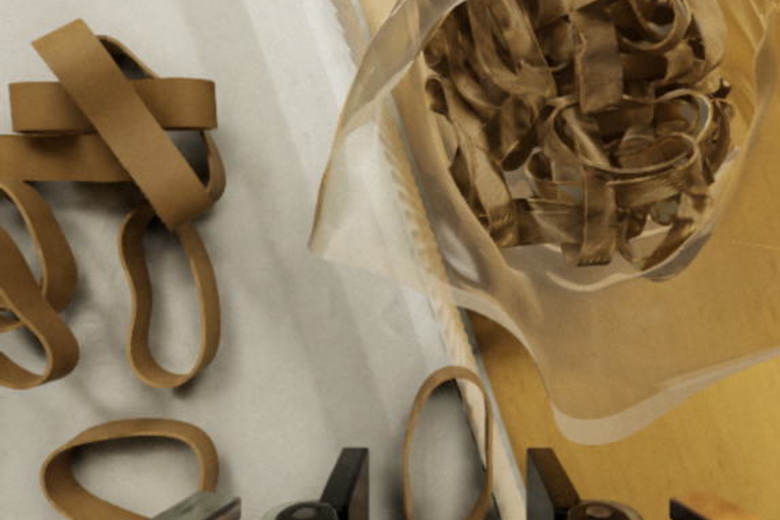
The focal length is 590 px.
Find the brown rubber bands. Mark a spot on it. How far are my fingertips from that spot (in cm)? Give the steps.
Where the fingertips would meet: pixel (447, 481), depth: about 16.1 cm
Brown rubber bands: pixel (66, 285), depth: about 16.5 cm
Forward = object depth - fingertip depth = 16.5 - 16.1 = 0.4 cm
Right of the fingertips: about -10.6 cm
Down from the fingertips: about -5.3 cm
Straight-line distance = sqrt(forward^2 + right^2 + down^2) = sqrt(0.4^2 + (-10.6)^2 + (-5.3)^2) = 11.9 cm
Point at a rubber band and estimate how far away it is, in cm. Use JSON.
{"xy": [136, 268], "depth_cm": 17.5}
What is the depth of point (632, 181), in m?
0.183
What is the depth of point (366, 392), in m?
0.176
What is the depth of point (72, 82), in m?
0.136
